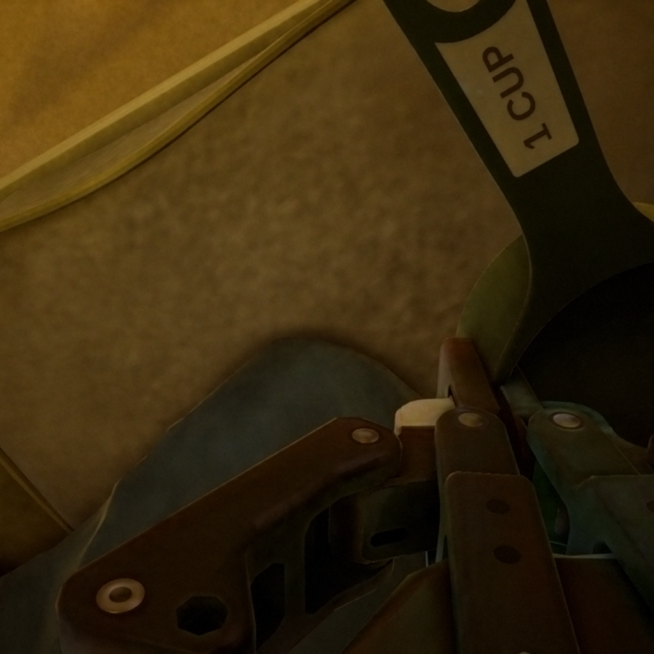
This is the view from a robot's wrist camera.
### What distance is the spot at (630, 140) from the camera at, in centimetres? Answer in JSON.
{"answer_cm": 28.6}

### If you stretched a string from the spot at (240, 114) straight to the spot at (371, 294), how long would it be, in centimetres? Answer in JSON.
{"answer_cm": 9.3}

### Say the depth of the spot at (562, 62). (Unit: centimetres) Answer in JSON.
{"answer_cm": 12.1}

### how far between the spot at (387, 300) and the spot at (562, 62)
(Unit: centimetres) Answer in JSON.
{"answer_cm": 19.8}

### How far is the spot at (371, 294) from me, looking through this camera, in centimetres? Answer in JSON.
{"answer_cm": 31.4}

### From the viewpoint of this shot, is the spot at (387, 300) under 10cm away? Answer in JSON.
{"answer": false}

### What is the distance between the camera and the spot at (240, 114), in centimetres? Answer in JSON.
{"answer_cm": 29.6}

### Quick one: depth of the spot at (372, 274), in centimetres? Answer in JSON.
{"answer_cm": 31.1}

